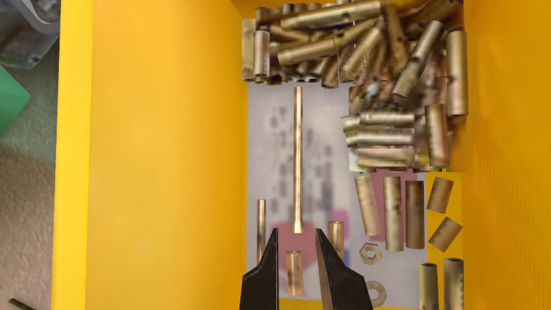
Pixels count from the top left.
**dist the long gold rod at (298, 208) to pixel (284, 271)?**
36 mm

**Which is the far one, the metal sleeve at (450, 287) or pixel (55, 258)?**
The metal sleeve at (450, 287)

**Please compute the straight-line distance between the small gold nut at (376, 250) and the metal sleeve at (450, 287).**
36 mm

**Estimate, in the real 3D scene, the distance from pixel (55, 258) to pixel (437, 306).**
157 mm

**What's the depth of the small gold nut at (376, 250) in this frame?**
169 mm

